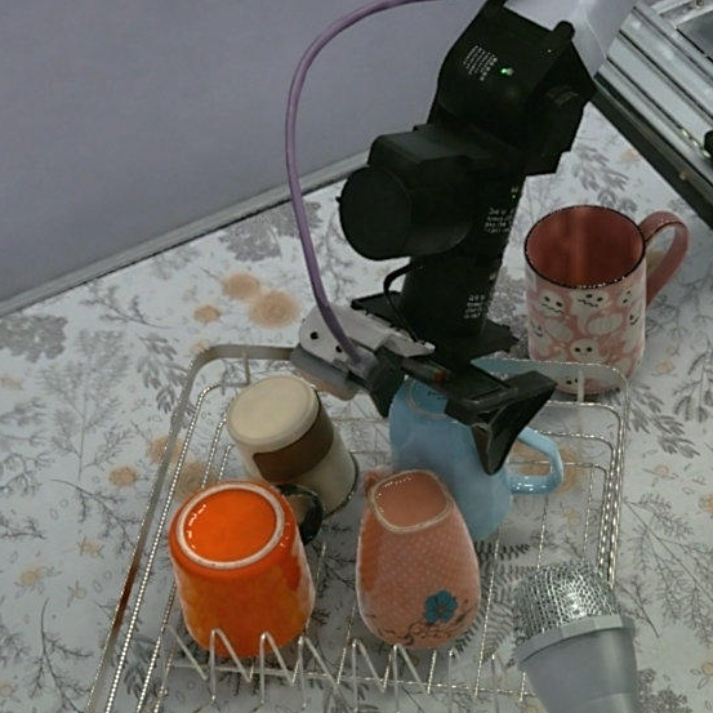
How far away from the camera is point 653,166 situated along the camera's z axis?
61.27 inches

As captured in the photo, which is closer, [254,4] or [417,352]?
[417,352]

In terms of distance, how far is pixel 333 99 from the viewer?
1610 millimetres

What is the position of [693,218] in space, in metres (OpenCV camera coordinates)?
(0.275, -0.113, 1.490)

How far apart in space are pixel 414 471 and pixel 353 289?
33.6 centimetres

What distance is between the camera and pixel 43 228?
1553 mm

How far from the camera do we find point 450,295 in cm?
112.4

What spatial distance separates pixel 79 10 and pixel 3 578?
448mm

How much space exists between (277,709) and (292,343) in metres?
0.34

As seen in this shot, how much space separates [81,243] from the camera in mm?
1583

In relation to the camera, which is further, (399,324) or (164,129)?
(164,129)

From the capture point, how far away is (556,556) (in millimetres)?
1274

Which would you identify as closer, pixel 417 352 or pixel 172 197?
pixel 417 352

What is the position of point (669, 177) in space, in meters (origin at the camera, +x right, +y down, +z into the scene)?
(0.265, -0.152, 1.545)

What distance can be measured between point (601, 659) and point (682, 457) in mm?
624

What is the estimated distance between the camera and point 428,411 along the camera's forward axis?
119.2 centimetres

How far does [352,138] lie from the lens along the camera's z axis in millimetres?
1651
